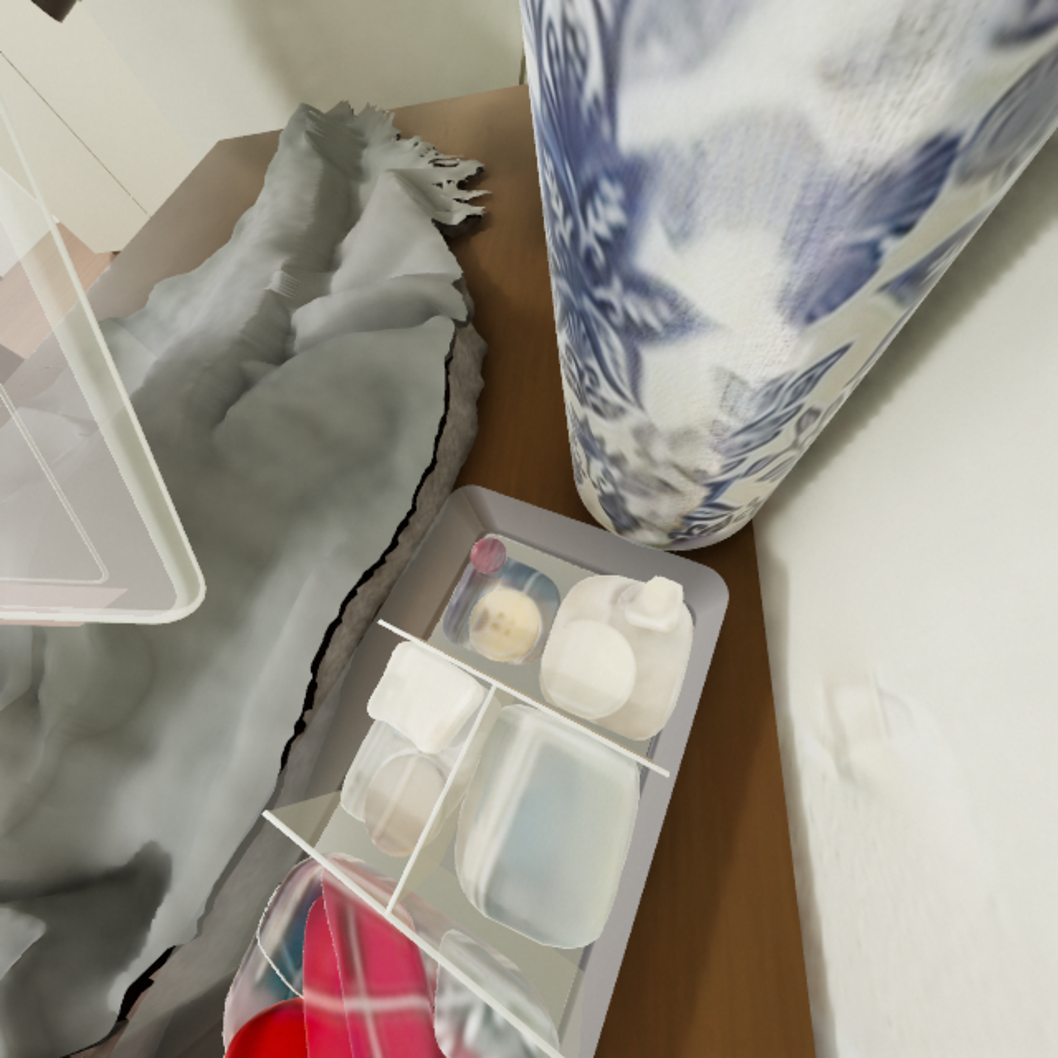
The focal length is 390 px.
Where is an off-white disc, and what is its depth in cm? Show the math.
Pixel: (594, 675)
Edge pixels: (589, 620), (589, 719)
Apparent size = 719 - 620 = 99 px
Actual size ≈ 2.8 cm
Distance = focal length × actual size / apparent size = 390 × 2.8 / 99 = 11.0 cm
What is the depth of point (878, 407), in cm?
9.4
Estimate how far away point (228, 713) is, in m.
0.144
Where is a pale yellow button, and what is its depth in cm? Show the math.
Pixel: (511, 633)
Edge pixels: (504, 588), (504, 660)
Apparent size = 660 - 588 = 72 px
Actual size ≈ 2.5 cm
Distance = focal length × actual size / apparent size = 390 × 2.5 / 72 = 13.5 cm
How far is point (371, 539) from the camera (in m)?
0.147
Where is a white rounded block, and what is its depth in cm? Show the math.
Pixel: (435, 700)
Edge pixels: (385, 672), (462, 724)
Apparent size = √((462 - 385)² + (724 - 672)²) = 93 px
Actual size ≈ 2.8 cm
Distance = focal length × actual size / apparent size = 390 × 2.8 / 93 = 11.7 cm
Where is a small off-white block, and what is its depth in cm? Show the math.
Pixel: (665, 610)
Edge pixels: (648, 628), (661, 577)
Apparent size = √((661 - 648)² + (628 - 577)²) = 53 px
Actual size ≈ 1.6 cm
Distance = focal length × actual size / apparent size = 390 × 1.6 / 53 = 11.8 cm
